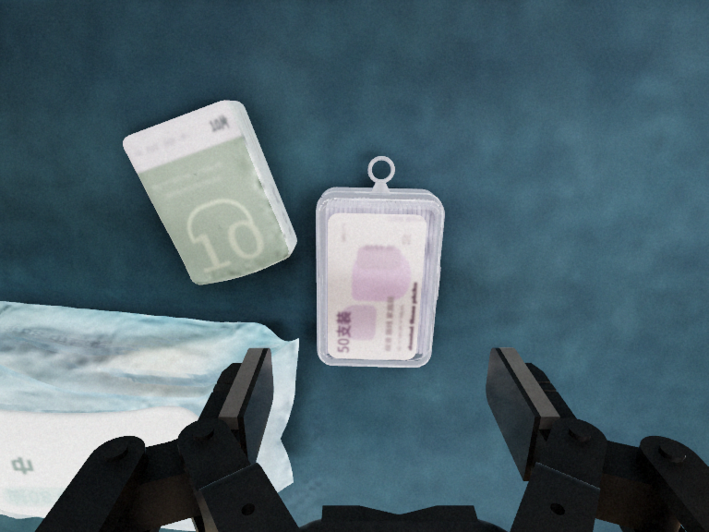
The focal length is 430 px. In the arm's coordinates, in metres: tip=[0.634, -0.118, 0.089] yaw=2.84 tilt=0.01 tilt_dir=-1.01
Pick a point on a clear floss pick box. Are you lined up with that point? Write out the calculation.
Clear floss pick box: at (400, 255)
Spot straight below the gripper: (374, 302)
Error right in the image ≈ 0.011 m
Error up in the image ≈ 0.023 m
Image right, in the arm's axes = (cos(yaw), sin(yaw)) = (cos(2.84), sin(2.84)) = (-0.955, 0.297)
Image up, in the arm's axes = (-sin(yaw), cos(yaw)) = (-0.297, -0.955)
Move = error right * image right + error up * image up = 0.011 * (-0.955, 0.297) + 0.023 * (-0.297, -0.955) = (-0.017, -0.019) m
New position = tip + move = (0.634, -0.118) + (-0.017, -0.019) = (0.617, -0.137) m
Distance to move = sqrt((-0.017)^2 + (-0.019)^2) = 0.025 m
Lined up (within 0.02 m)? 0.025 >= 0.02, so no
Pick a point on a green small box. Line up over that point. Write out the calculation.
Green small box: at (221, 170)
Spot straight below the gripper: (374, 302)
Error right in the image ≈ -0.066 m
Error up in the image ≈ 0.061 m
Image right, in the arm's axes = (cos(yaw), sin(yaw)) = (cos(2.84), sin(2.84)) = (-0.955, 0.297)
Image up, in the arm's axes = (-sin(yaw), cos(yaw)) = (-0.297, -0.955)
Move = error right * image right + error up * image up = -0.066 * (-0.955, 0.297) + 0.061 * (-0.297, -0.955) = (0.045, -0.078) m
New position = tip + move = (0.634, -0.118) + (0.045, -0.078) = (0.679, -0.196) m
Distance to move = sqrt(0.045^2 + (-0.078)^2) = 0.090 m
Lined up already (within 0.02 m)? 0.090 >= 0.02, so no
